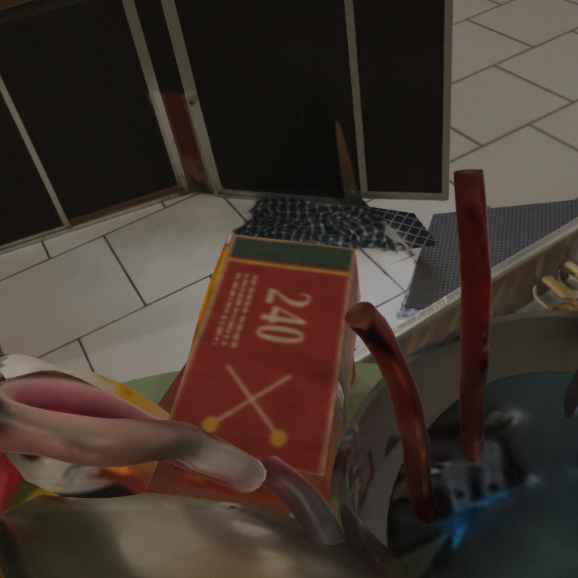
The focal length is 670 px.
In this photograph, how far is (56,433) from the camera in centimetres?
9.8

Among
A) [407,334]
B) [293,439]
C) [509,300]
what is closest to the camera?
[293,439]

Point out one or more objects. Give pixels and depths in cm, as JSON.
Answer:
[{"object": "skewer", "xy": [565, 294], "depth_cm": 63.0}, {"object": "dark red utensil", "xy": [472, 327], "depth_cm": 17.2}, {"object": "pink scissors", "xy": [56, 415], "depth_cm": 10.1}]

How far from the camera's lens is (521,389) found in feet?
0.698

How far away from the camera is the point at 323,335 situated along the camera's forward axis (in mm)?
248

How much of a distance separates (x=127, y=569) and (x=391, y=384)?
72mm

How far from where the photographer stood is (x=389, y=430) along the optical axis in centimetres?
21.2

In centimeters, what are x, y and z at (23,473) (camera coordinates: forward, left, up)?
(22.9, 9.1, -6.3)

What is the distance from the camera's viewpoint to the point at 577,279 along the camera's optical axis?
0.675 m

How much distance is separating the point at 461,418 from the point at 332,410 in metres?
0.044

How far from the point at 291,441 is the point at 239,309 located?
0.066 metres

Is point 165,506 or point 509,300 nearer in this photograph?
point 165,506

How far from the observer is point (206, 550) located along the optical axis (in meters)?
0.120

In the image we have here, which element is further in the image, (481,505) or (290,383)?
(290,383)

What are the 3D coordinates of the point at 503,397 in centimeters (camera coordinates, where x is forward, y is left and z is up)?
(21.2, -6.8, -3.4)

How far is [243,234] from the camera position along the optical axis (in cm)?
198.2

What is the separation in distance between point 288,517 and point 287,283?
143 millimetres

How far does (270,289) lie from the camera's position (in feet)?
0.884
